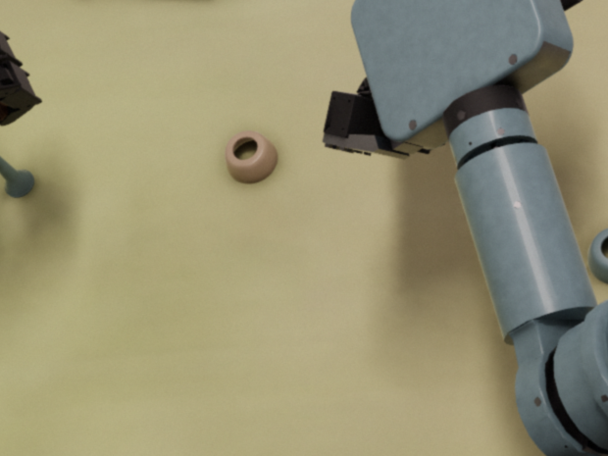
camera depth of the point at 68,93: 101 cm.
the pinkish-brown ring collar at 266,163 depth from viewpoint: 92 cm.
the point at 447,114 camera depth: 65 cm.
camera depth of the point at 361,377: 84 cm.
